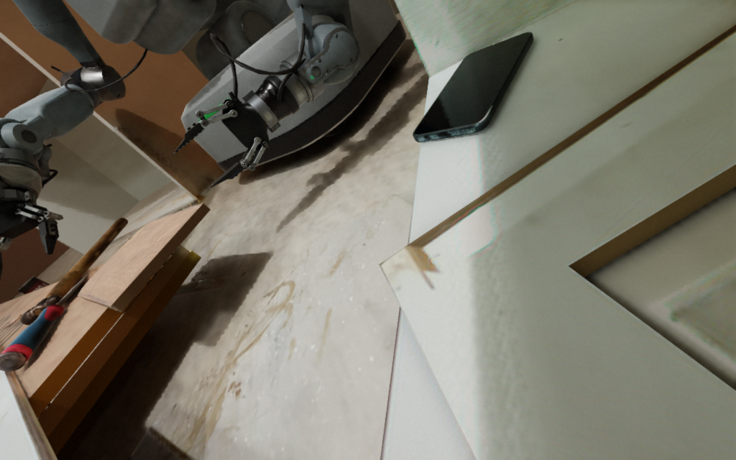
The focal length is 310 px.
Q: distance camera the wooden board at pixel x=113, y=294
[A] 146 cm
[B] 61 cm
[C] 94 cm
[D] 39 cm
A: [D] 39 cm
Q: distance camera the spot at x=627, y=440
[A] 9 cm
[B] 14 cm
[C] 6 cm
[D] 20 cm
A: [A] 9 cm
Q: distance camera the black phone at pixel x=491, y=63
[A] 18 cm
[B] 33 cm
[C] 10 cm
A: [B] 33 cm
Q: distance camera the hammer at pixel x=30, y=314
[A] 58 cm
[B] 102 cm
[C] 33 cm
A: [A] 58 cm
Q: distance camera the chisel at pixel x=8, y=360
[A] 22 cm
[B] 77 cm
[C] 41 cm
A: [C] 41 cm
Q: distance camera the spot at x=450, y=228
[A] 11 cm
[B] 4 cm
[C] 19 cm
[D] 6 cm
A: [C] 19 cm
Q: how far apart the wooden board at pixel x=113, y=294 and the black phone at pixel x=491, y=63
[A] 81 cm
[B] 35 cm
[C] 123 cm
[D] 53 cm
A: [D] 53 cm
